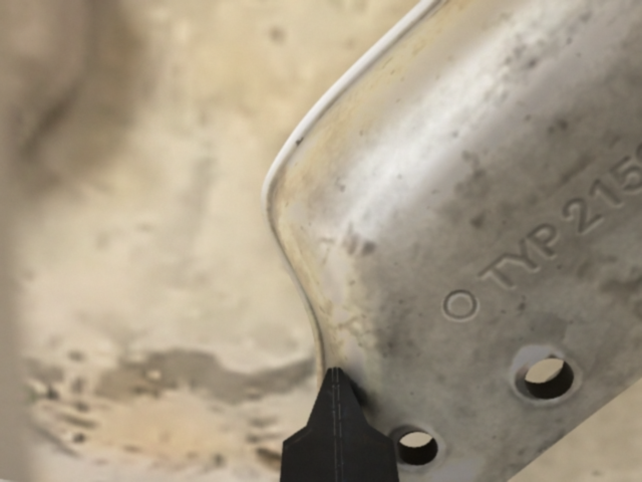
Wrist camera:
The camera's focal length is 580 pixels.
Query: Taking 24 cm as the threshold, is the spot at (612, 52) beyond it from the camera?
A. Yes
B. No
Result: B. No
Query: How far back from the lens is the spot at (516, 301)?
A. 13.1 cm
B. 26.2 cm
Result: A. 13.1 cm
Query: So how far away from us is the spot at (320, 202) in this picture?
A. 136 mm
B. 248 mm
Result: A. 136 mm
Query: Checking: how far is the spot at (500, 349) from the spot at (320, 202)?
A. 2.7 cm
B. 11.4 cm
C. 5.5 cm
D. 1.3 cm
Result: C. 5.5 cm
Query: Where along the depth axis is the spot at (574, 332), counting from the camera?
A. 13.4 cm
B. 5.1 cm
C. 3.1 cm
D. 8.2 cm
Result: A. 13.4 cm
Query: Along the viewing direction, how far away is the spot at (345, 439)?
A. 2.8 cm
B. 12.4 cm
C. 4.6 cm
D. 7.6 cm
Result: B. 12.4 cm
